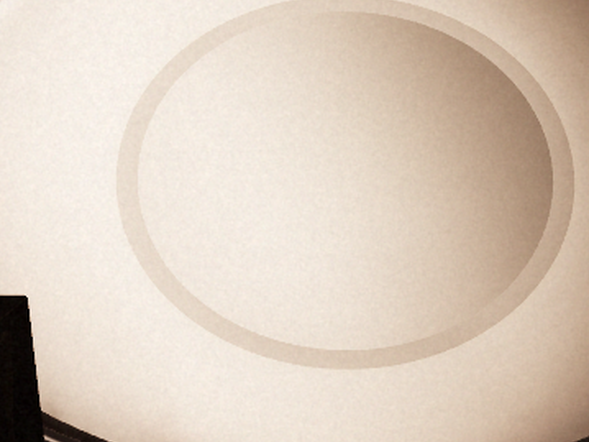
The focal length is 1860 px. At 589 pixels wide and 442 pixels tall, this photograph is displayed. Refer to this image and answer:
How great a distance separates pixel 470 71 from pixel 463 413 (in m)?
0.038

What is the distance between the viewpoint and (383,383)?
0.534 ft

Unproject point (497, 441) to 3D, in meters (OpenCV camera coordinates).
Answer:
(0.018, 0.019, 0.159)

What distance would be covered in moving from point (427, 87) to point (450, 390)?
0.111 ft

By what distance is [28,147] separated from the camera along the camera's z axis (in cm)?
17.7

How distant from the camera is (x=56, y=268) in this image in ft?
0.557

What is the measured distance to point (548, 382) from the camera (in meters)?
0.162

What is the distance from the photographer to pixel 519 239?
17.1 centimetres

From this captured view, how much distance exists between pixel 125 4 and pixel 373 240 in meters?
0.037

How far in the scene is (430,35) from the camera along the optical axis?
0.608 feet

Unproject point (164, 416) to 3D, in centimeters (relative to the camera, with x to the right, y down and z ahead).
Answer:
(-1.1, 1.7, 16.1)

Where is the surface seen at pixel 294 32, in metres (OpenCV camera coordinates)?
(0.000, -0.019, 0.186)

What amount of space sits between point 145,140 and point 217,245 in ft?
0.046

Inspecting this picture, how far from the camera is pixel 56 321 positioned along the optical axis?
0.167 m

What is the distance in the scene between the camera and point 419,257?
6.71 inches

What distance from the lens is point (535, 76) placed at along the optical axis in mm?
182
